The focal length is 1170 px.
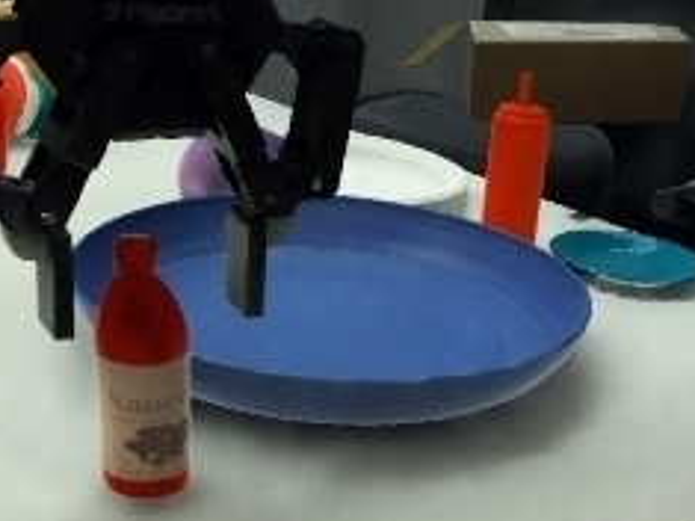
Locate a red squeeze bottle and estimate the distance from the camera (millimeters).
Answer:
(516, 190), 695 millimeters

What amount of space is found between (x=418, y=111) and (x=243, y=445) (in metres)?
1.03

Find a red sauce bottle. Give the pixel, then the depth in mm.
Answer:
(152, 412), 415 mm

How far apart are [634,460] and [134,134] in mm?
249

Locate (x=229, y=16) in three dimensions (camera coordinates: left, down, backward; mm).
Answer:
(37, -77, -384)

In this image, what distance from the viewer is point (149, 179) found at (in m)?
0.83

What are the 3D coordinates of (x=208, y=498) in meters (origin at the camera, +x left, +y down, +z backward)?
(0.051, 0.089, -0.436)

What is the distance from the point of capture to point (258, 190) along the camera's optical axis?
0.41 meters

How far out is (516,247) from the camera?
645 millimetres

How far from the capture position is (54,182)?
37.6cm

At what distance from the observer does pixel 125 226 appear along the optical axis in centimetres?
62.2

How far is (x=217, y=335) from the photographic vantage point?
0.56 metres

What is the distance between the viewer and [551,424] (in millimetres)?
514

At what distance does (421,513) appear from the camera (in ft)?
1.43
